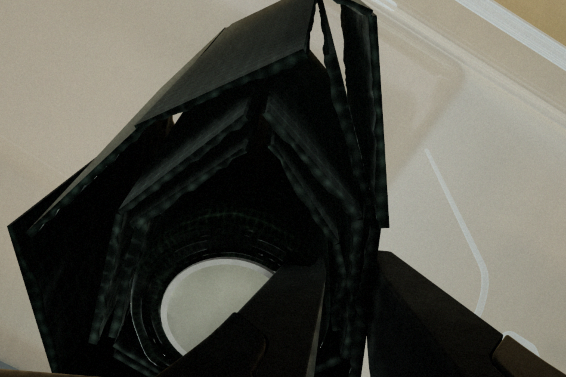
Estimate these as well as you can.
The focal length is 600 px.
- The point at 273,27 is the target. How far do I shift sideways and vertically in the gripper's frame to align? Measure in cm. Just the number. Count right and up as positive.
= (-1.4, 4.1)
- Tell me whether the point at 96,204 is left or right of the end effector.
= left
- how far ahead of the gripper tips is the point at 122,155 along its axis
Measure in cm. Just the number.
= 4.7
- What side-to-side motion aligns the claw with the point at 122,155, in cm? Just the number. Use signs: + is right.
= -5.3
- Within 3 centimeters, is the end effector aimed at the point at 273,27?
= no
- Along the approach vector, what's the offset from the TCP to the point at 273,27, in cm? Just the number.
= 3.5
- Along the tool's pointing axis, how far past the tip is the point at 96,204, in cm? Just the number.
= 2.7
